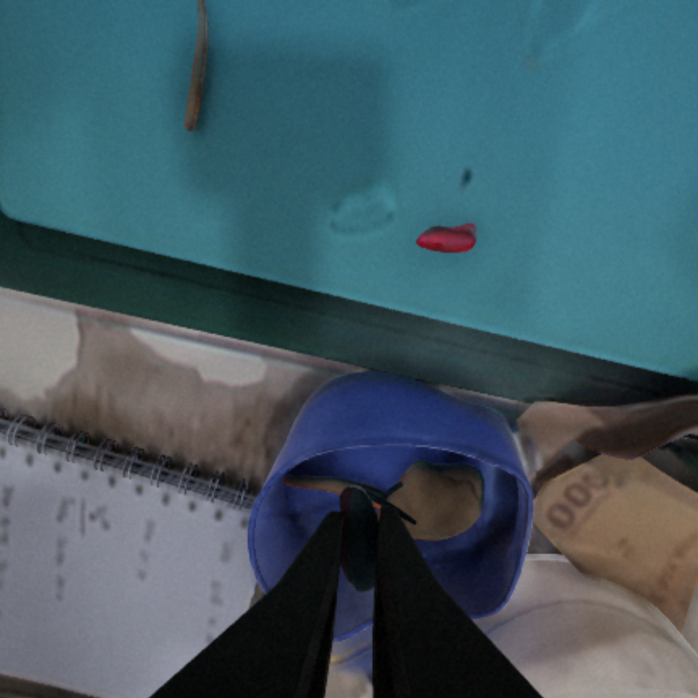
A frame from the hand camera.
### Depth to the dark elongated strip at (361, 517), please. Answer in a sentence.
The depth of the dark elongated strip at (361, 517) is 10.6 centimeters.

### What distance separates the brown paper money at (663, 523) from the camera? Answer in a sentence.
Judging by eye, the brown paper money at (663, 523) is 15.3 centimeters from the camera.

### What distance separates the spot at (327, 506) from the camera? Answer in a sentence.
The camera depth at the spot at (327, 506) is 16.3 centimeters.

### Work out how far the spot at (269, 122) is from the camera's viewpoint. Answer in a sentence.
The z-distance from the camera to the spot at (269, 122) is 12.3 centimeters.

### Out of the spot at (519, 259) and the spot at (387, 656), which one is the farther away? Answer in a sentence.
Of the pair the spot at (519, 259) and the spot at (387, 656), the one farther out is the spot at (519, 259).

